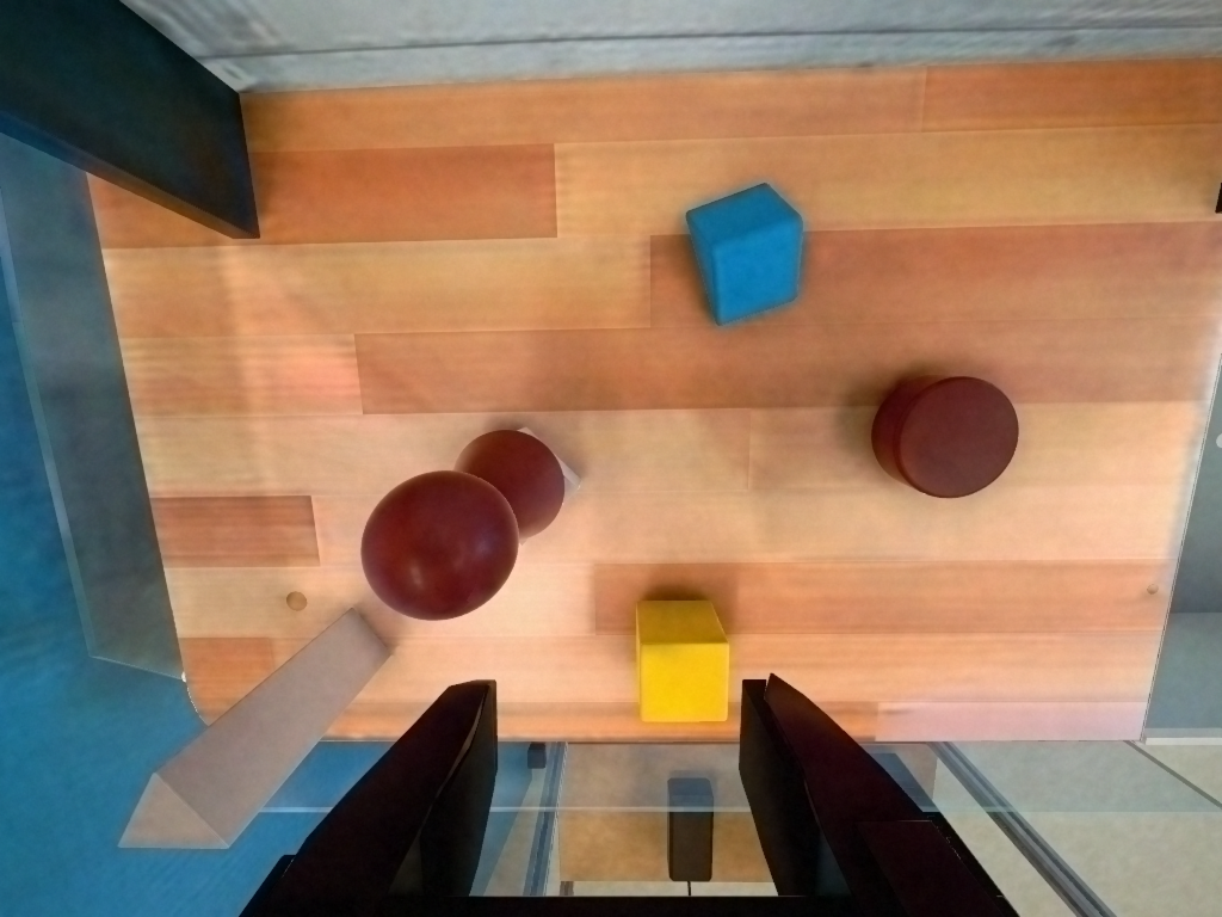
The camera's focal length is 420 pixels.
Width across the yellow block near (699, 675), please. 31 mm
how wide the tall beige block near (183, 792) is? 25 mm
Tell me how wide the dark red pawn near (430, 561) is. 28 mm
Who is nearer to the camera, the dark red pawn near (430, 561) or the tall beige block near (183, 792)? the dark red pawn
